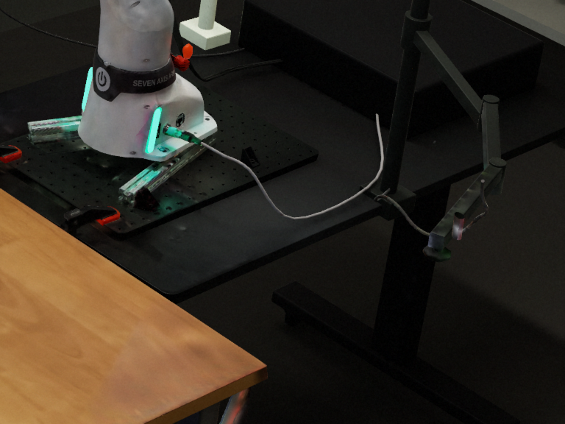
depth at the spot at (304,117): 3.73 m
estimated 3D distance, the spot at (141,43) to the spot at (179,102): 0.14 m
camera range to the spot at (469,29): 3.90 m
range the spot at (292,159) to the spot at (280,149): 0.03 m
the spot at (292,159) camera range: 3.58 m
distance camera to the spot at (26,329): 3.02 m
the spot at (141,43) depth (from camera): 3.35 m
